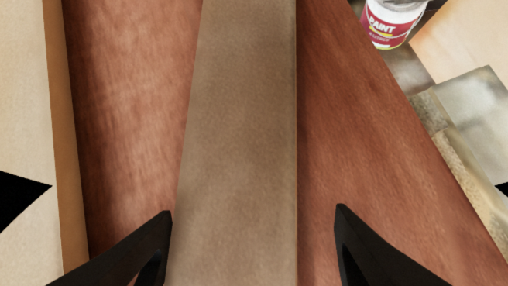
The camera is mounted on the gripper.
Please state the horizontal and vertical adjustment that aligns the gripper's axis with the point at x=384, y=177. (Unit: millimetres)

right: 60 mm; up: 3 mm

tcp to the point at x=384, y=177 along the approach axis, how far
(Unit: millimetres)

approx. 23 mm

